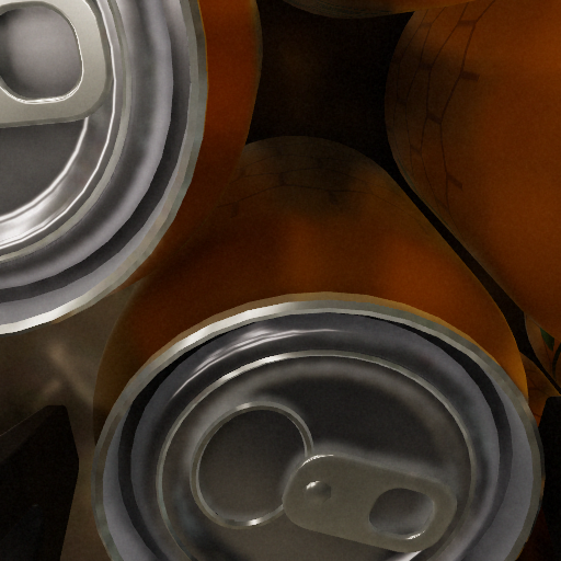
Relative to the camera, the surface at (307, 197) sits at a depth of 8.7 centimetres.
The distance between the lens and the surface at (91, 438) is 18.3 centimetres.
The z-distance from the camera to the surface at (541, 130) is 6.6 centimetres.
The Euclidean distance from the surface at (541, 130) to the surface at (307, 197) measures 3.3 centimetres.
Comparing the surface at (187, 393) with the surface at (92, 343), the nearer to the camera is the surface at (187, 393).
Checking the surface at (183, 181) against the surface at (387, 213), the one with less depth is the surface at (183, 181).
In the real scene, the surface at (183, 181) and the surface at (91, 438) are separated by 14.6 centimetres, point to point.
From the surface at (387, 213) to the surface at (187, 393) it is 3.9 centimetres.
